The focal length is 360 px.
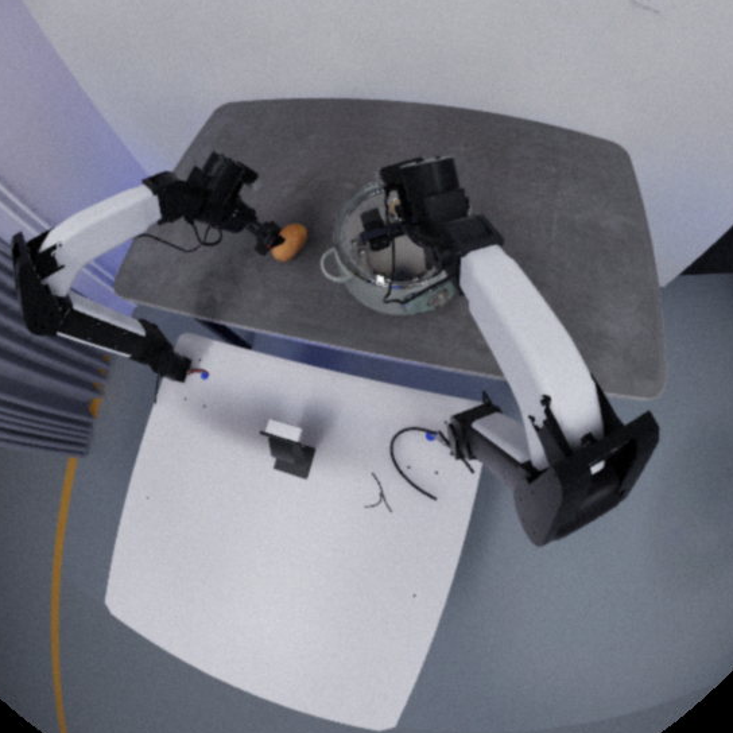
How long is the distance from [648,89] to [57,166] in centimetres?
206.8

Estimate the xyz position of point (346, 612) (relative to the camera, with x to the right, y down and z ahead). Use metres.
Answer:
(-0.030, 0.450, 0.558)

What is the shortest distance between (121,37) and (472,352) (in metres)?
1.447

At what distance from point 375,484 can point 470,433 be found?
9.39 inches

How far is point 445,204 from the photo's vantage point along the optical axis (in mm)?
341

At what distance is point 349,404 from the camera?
666 mm

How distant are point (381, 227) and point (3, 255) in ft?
4.607

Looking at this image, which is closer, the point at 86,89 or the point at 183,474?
the point at 183,474

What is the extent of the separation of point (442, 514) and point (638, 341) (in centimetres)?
54.4

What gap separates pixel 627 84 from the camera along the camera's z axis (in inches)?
22.38

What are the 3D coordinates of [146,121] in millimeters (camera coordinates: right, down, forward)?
(-925, -980, 1056)

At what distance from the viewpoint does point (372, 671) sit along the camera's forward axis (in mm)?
518

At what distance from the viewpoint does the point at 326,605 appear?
564 mm

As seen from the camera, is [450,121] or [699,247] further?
[699,247]

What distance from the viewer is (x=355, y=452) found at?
2.105ft

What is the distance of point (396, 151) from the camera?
80.9 centimetres

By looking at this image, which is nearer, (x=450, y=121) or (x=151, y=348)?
(x=151, y=348)

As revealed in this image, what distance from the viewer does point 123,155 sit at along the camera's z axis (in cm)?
122.8

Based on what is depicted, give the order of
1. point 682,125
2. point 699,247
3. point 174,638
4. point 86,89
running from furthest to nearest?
1. point 699,247
2. point 86,89
3. point 682,125
4. point 174,638

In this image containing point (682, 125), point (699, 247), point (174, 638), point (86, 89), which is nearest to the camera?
point (174, 638)

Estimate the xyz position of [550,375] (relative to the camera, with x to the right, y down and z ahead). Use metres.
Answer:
(0.127, 0.010, 0.230)

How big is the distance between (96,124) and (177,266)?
1.066m

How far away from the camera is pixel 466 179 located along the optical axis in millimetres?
768
